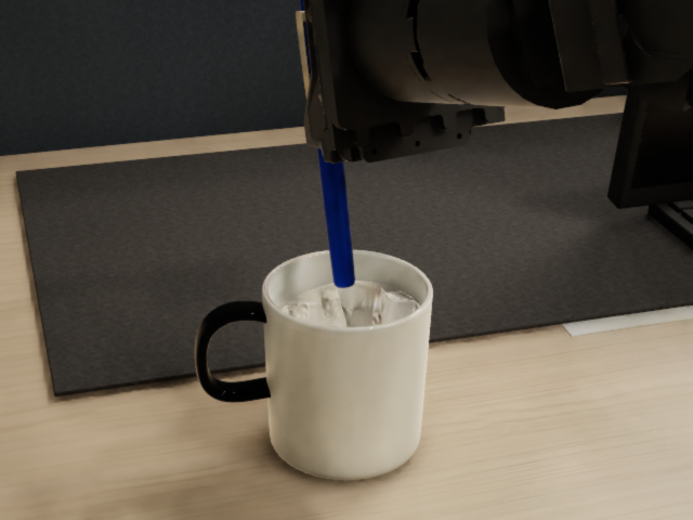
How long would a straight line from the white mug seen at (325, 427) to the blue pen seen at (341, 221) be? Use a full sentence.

As the crow flies, the white mug seen at (325, 427) to the blue pen seen at (341, 221) is 9.9cm.

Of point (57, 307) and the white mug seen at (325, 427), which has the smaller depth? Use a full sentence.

Point (57, 307) and the white mug seen at (325, 427) differ in depth, and the closer of them is the white mug seen at (325, 427).

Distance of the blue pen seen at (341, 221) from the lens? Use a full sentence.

From the viewpoint of this photo, the blue pen seen at (341, 221) is 60.6cm away.

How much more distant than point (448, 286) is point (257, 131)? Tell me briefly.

Relative to point (448, 286), point (257, 131) is further back by 24.9cm.

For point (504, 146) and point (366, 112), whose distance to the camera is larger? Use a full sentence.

Between point (504, 146) and point (366, 112), the greater distance from the camera belongs to point (504, 146).

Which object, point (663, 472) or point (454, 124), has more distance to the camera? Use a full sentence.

Seen from the camera, of point (663, 472) and point (454, 124) the further one is point (663, 472).

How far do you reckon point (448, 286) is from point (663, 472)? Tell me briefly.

Straight-line distance, point (448, 286) to point (663, 472): 20.8cm.

